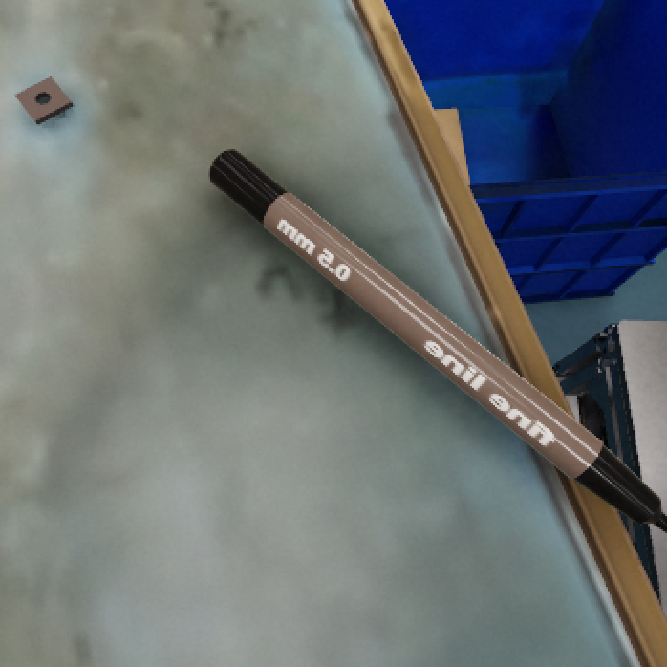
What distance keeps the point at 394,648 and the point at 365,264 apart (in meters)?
0.08

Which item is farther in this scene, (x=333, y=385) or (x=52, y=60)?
(x=52, y=60)

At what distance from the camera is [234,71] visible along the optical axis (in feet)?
0.49

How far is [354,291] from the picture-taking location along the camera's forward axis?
12.1 cm

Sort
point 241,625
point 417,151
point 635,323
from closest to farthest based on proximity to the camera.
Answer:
1. point 241,625
2. point 417,151
3. point 635,323

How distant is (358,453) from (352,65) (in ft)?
0.34

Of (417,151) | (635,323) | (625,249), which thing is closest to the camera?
(417,151)

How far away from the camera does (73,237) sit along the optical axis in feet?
0.44

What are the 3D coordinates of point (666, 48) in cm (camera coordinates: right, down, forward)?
(45.3, -38.7, 72.9)

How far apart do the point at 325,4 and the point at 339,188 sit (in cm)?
6.1

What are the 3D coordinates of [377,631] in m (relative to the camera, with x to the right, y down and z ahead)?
(0.009, 0.057, 0.107)

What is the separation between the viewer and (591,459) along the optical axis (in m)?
0.11

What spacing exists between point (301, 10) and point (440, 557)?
0.483 ft

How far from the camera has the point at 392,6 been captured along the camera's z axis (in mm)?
839

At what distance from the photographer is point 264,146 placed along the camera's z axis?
0.468 feet

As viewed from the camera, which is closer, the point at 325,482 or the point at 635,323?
the point at 325,482

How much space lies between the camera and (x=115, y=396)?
0.12m

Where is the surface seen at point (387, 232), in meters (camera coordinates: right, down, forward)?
(0.013, -0.025, 0.135)

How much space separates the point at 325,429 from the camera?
12.0cm

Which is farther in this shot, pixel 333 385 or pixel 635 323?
pixel 635 323

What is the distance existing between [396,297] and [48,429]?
77mm

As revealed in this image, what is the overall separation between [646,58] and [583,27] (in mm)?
182

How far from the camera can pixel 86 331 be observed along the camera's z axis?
0.413ft
